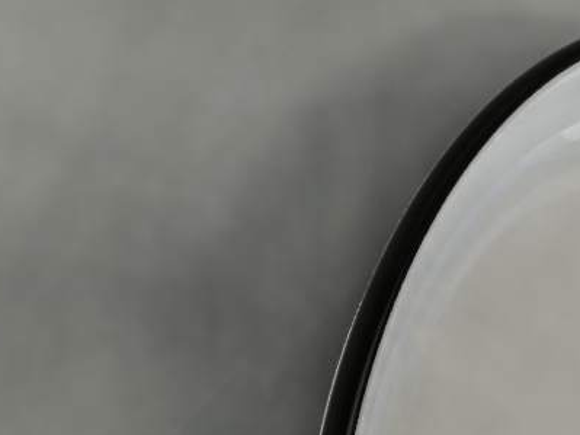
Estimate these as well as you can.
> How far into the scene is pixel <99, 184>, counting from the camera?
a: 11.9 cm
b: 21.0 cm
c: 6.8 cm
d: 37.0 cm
a
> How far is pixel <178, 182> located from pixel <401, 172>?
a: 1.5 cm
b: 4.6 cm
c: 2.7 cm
b
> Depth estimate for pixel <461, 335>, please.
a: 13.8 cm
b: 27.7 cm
a
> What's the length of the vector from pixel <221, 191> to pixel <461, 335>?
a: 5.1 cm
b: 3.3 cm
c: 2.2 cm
a
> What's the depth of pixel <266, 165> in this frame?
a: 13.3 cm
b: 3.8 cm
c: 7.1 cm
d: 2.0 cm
a
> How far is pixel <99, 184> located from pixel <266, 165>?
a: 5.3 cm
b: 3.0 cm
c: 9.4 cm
b
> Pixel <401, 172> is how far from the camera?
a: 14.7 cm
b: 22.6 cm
a
